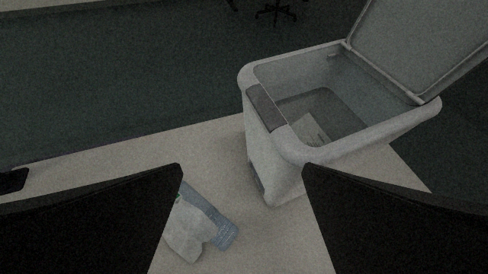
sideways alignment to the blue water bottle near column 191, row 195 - left by 5 inches
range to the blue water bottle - 17 inches
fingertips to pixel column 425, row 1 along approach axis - 7 inches
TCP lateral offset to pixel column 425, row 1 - right by 8 inches
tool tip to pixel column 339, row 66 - 13 inches
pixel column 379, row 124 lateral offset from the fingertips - right by 6 inches
